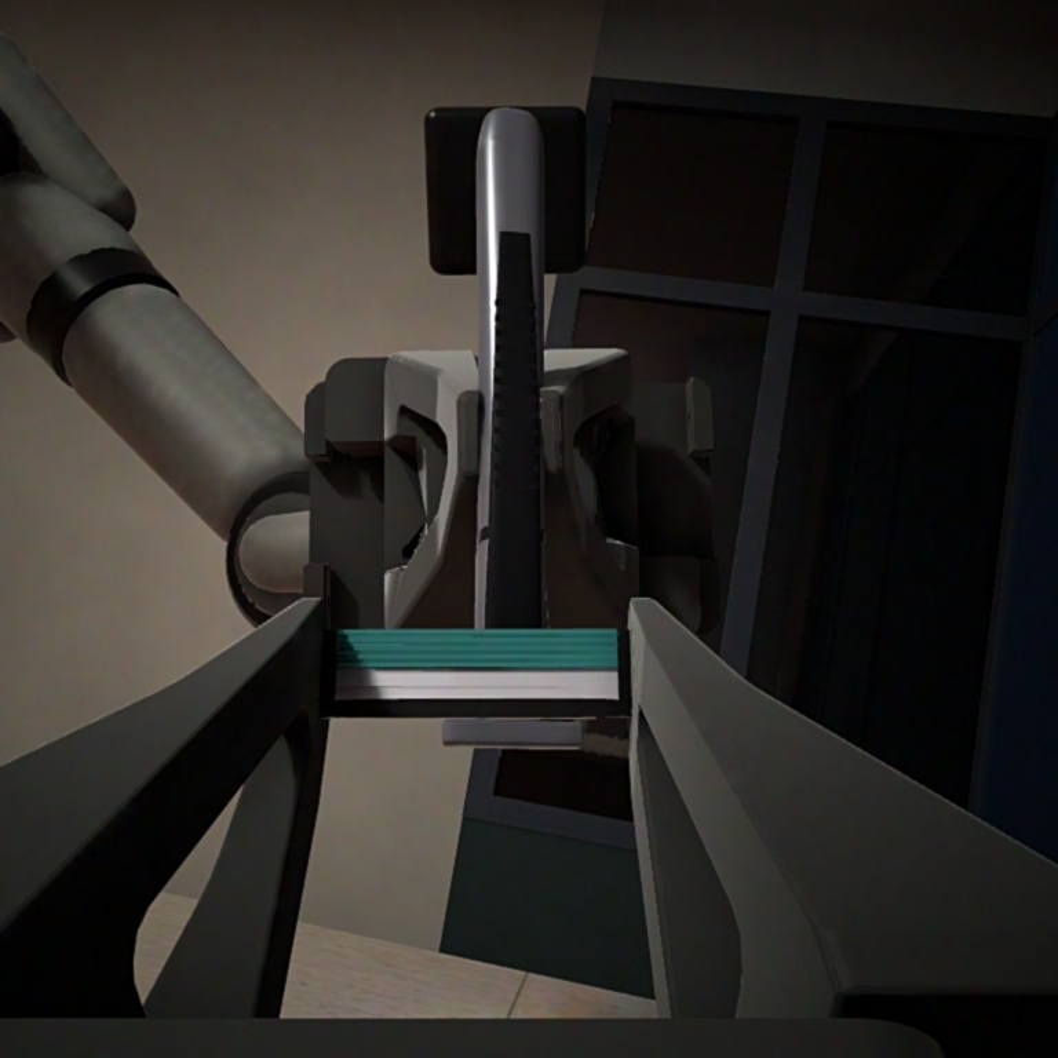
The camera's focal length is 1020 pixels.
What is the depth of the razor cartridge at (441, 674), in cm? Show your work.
Real size: about 3.9 cm
Endpoints: (319, 674), (630, 674)
Size in the image = 630 - 319 = 311 px
Distance = focal length * real size / size in the image = 1020 * 3.9 / 311 = 12.8 cm
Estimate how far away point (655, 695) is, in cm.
10.7
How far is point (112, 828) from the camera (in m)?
0.07
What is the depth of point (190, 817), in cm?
8.4
